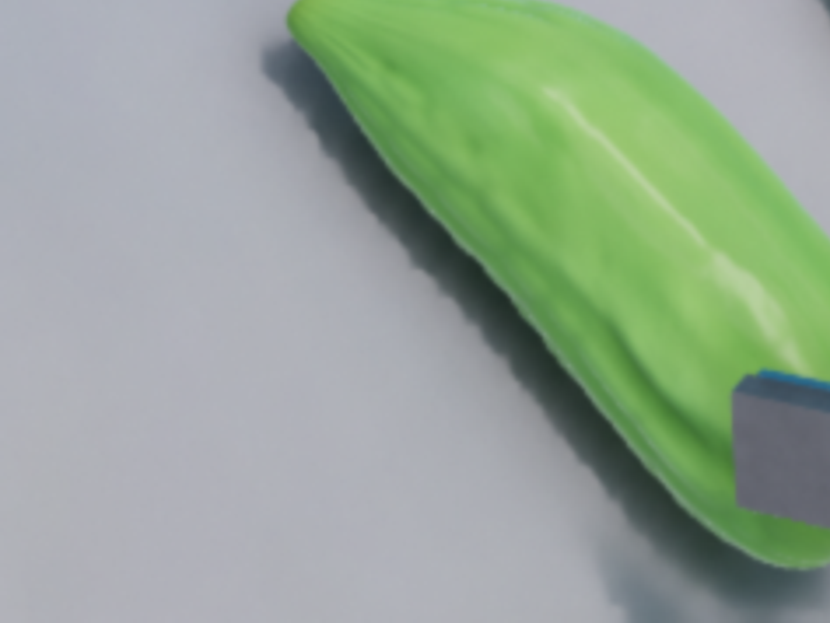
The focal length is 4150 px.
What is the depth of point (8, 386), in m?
0.64
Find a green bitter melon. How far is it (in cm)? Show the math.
Position in the image: (586, 236)
Endpoints: (522, 318), (738, 132)
Size in pixels = √((738 − 522)² + (318 − 132)²) = 285 px
True size ≈ 4.9 cm
Distance from the camera = focal length × true size / size in pixels = 4150 × 4.9 / 285 = 71.4 cm
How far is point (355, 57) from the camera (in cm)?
70.4
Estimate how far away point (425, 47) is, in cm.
70.0
